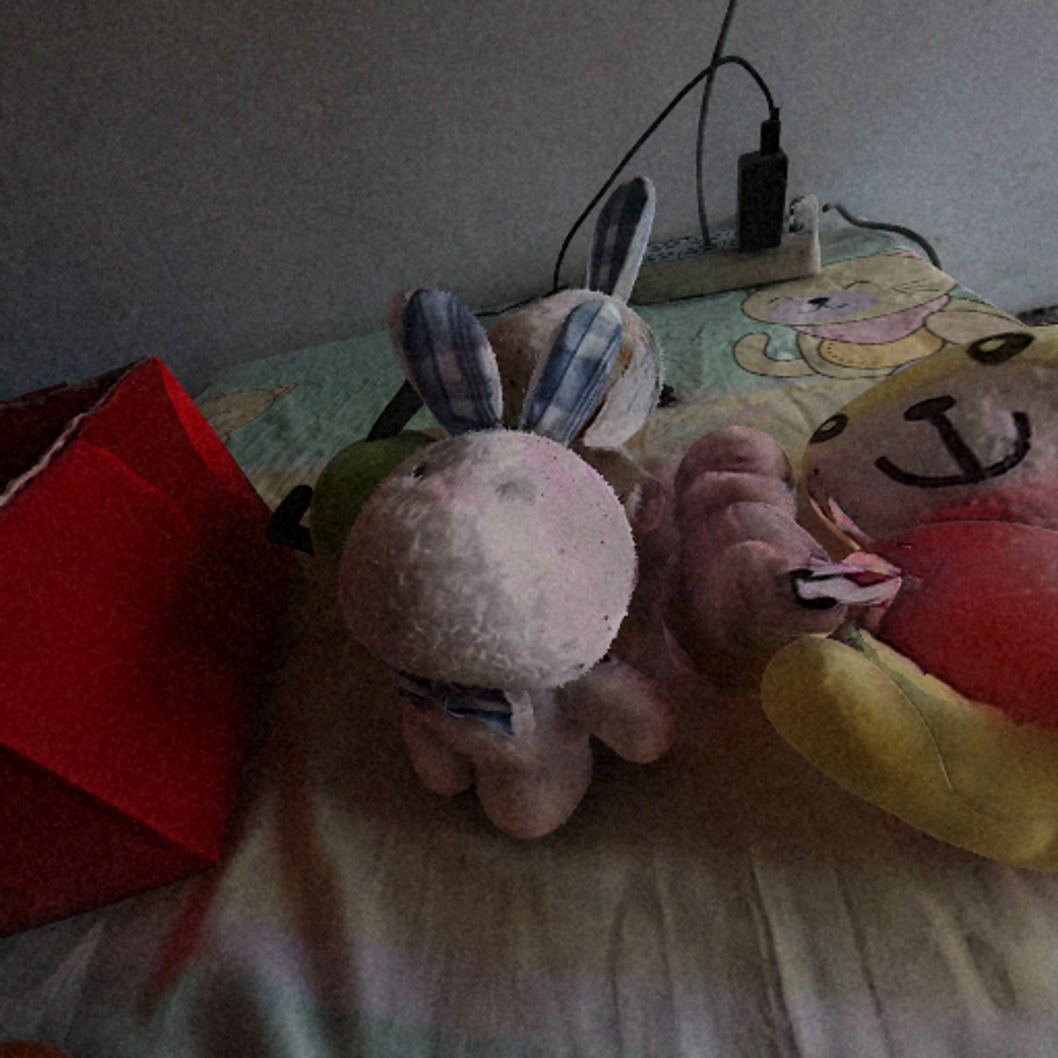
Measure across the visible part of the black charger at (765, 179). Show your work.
Actual size ≈ 3.4 cm
Edge pixels: (737, 178), (786, 180)
Apparent size = √((786 − 737)² + (180 − 178)²) = 49 px
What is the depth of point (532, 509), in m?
0.12
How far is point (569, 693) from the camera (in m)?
0.14
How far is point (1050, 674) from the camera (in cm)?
10.3
